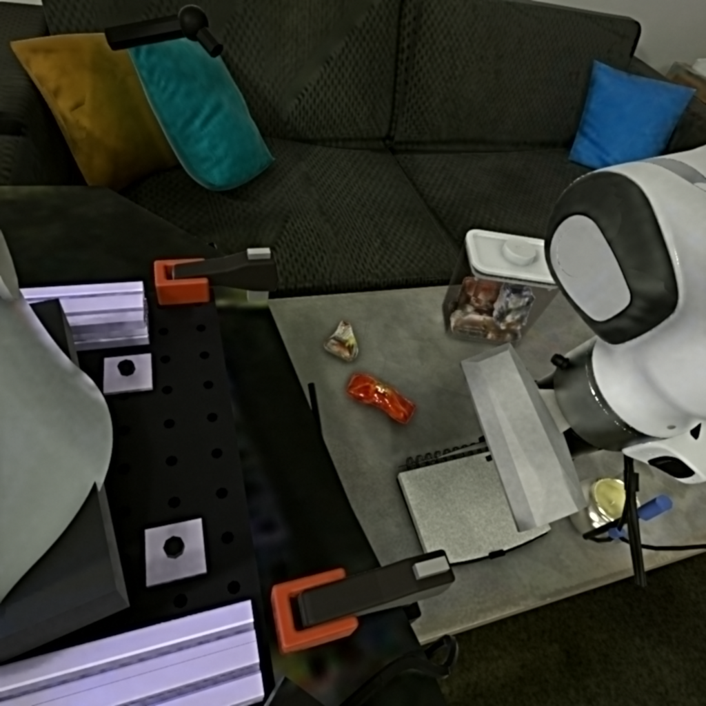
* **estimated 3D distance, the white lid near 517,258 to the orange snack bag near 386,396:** 29.2 centimetres
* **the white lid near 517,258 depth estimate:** 73.6 centimetres
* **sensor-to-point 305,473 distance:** 30.1 centimetres
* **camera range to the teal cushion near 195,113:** 87.7 centimetres
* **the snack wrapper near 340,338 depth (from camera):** 76.9 centimetres
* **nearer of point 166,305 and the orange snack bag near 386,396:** point 166,305
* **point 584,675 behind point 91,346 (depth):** 63.1 centimetres
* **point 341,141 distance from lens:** 127.6 centimetres
